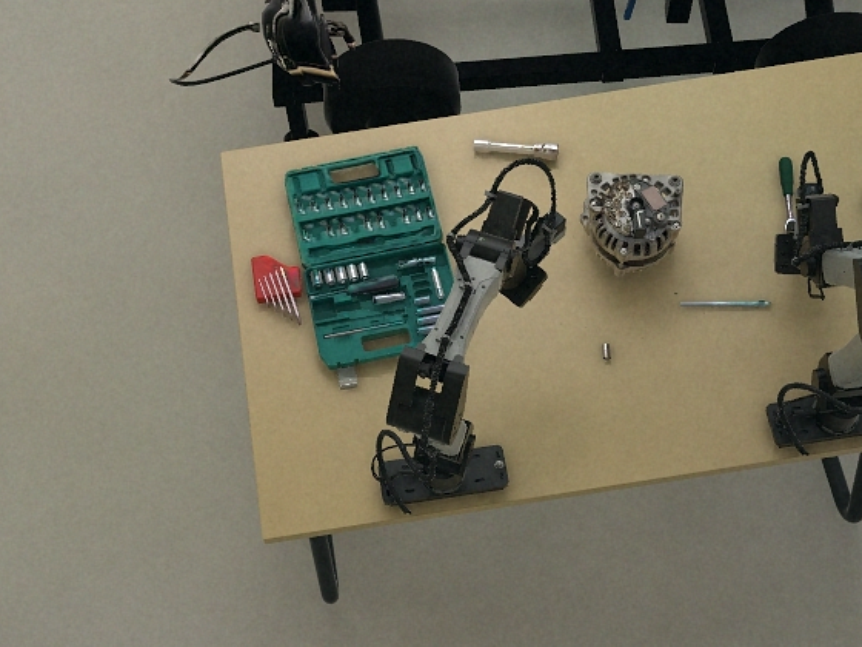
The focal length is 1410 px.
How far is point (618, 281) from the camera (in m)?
2.39
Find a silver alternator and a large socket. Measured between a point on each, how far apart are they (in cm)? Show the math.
Silver alternator: at (621, 241), depth ~ 227.7 cm
Large socket: at (550, 151), depth ~ 248.8 cm
Gap across the image ~ 18.3 cm
Depth gap = 248.8 - 227.7 = 21.1 cm
Distance = sqrt(gap across the image**2 + depth gap**2) = sqrt(18.3**2 + 21.1**2) = 27.9 cm
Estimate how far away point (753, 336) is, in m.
2.32
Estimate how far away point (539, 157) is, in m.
2.52
